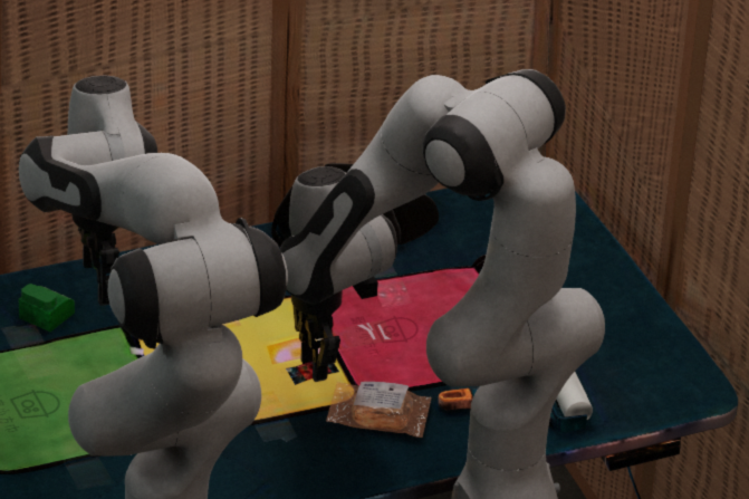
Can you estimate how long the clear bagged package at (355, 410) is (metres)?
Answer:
0.14 m or so.
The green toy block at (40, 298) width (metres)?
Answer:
Something like 0.08 m.
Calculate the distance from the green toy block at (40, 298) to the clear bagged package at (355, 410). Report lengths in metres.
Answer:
Around 0.54 m.
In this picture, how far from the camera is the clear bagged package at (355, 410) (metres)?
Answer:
Roughly 4.12 m from the viewpoint.
